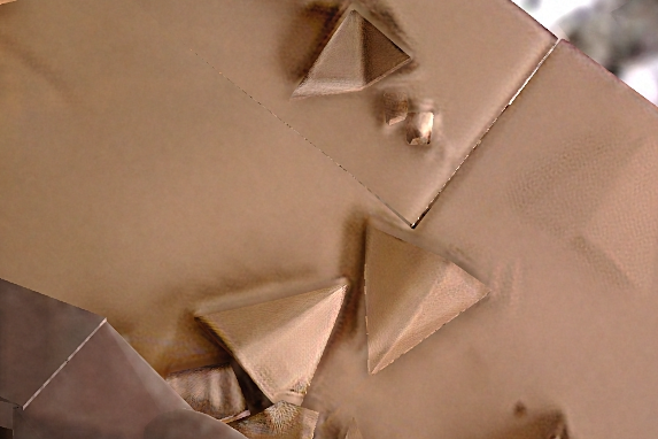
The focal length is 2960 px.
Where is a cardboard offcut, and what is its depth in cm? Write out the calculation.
Position in the image: (403, 279)
Endpoints: (365, 240), (431, 334)
Size in pixels = sqrt((431 - 365)^2 + (334 - 240)^2) = 115 px
Actual size: about 4.5 cm
Depth = focal length * actual size / size in pixels = 2960 * 4.5 / 115 = 115.8 cm
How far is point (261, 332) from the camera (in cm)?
112.4
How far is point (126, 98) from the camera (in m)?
1.149
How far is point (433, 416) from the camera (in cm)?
113.6
